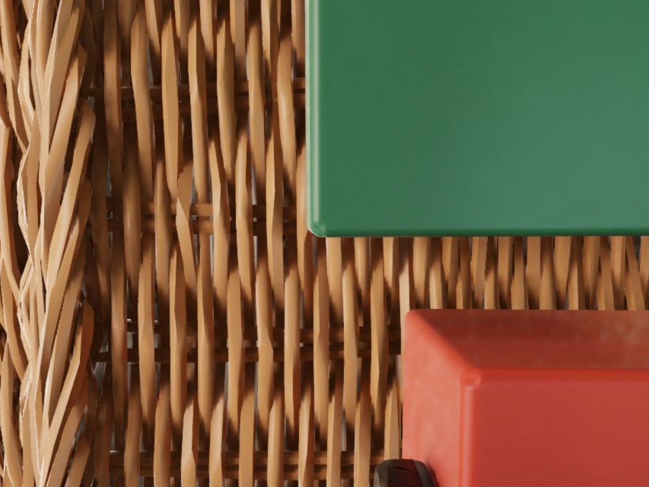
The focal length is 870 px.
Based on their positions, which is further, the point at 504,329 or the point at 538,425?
the point at 504,329

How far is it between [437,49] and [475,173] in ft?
0.053

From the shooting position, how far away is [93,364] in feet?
0.548

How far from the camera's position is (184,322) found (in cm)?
16.4

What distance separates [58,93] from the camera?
6.14 inches

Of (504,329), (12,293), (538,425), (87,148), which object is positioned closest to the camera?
(538,425)

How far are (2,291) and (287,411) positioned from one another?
3.27 inches

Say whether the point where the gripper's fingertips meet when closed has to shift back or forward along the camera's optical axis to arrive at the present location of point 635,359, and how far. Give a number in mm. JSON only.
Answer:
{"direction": "back", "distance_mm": 19}

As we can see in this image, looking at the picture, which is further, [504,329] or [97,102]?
[97,102]

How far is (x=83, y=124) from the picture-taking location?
0.516ft

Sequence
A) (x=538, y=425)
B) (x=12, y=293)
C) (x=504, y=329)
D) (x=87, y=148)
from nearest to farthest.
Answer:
1. (x=538, y=425)
2. (x=504, y=329)
3. (x=87, y=148)
4. (x=12, y=293)

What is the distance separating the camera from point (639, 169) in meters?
0.109

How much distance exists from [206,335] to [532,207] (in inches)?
2.98

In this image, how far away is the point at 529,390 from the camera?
0.094 metres

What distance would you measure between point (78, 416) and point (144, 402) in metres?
0.013

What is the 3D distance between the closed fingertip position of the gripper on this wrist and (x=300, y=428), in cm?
6.5

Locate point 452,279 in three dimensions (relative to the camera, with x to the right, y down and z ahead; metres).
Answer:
(0.024, 0.007, 0.167)

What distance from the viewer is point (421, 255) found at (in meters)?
0.165

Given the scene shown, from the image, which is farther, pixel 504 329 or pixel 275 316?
pixel 275 316

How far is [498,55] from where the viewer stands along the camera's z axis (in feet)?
0.356

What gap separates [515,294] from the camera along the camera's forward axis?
6.58 inches

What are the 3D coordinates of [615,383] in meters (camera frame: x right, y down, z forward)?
(0.031, 0.015, 0.094)

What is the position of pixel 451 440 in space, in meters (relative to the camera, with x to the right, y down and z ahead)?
(0.015, 0.023, 0.100)

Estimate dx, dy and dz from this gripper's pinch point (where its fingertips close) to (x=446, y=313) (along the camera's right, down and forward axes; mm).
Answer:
(-19, -26, 16)

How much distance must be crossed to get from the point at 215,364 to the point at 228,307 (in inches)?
0.50
